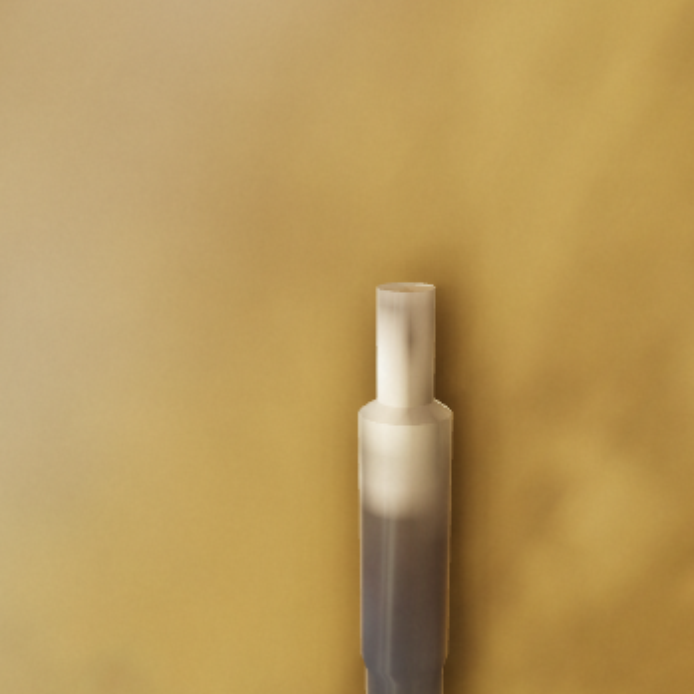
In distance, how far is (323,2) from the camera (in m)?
0.107

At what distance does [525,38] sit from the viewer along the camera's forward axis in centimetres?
10.7

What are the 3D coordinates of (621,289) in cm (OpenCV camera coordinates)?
(3.0, -0.6, 11.2)

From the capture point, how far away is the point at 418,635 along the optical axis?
0.111 meters

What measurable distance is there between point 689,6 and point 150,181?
5.7cm

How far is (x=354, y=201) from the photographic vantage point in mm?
111

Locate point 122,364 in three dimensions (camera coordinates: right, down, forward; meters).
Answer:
(-0.025, 0.002, 0.116)

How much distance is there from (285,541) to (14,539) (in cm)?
3.2

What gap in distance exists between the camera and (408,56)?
0.108m

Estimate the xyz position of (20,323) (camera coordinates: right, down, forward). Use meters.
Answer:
(-0.036, -0.002, 0.116)

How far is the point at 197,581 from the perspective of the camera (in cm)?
12.2

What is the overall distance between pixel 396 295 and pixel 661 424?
0.035 m

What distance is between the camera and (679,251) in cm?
11.1

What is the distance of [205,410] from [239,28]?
40 mm

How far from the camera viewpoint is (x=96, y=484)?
12.0 cm

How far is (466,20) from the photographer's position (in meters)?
0.107

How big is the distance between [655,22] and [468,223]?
27 mm
